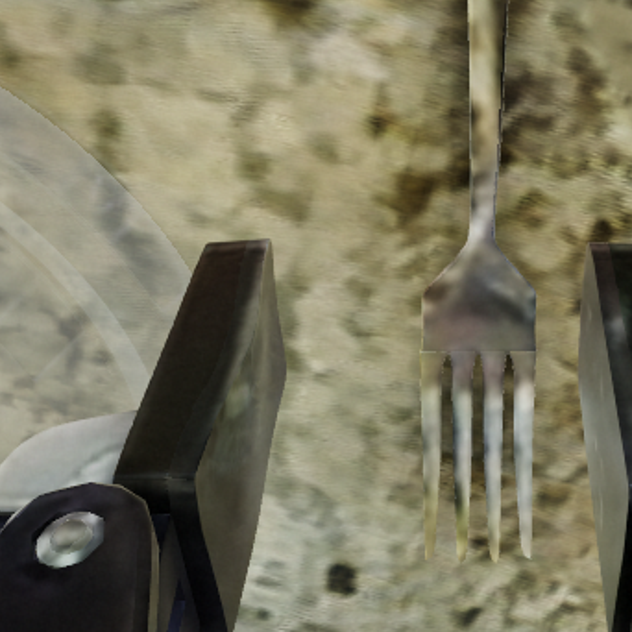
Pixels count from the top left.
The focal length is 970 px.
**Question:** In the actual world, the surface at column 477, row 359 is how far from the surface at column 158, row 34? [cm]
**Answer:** 10.1

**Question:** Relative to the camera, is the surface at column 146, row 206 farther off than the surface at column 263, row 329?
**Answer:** yes

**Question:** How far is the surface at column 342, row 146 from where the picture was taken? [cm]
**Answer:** 19.6

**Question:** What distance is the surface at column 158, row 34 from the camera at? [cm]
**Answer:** 18.6

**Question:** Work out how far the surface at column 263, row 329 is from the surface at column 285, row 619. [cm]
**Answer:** 19.9

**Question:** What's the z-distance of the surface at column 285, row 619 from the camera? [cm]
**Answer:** 28.9

